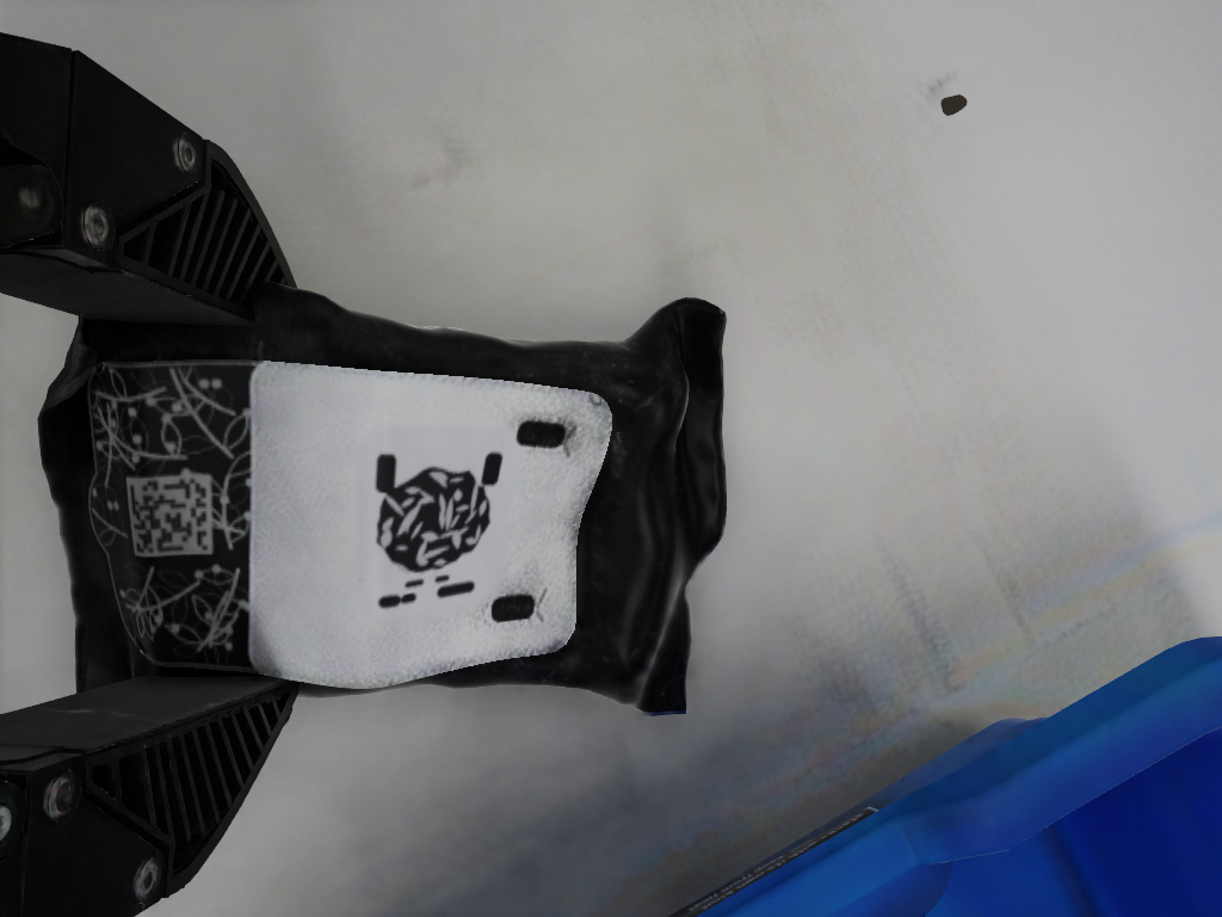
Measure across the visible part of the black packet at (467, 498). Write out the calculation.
True span ≈ 12.2 cm
Edge pixels: (47, 482), (726, 508)
Apparent span = sqrt((726 - 47)^2 + (508 - 482)^2) = 679 px
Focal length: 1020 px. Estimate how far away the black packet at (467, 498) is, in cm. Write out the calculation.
Distance = focal length * true span / apparent span = 1020 * 12.2 / 679 = 18.3 cm
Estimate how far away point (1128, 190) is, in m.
0.272
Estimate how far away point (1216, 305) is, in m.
0.275
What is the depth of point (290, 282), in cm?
17.6
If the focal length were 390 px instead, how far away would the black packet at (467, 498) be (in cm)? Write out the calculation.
Distance = focal length * true span / apparent span = 390 * 12.2 / 679 = 7.0 cm
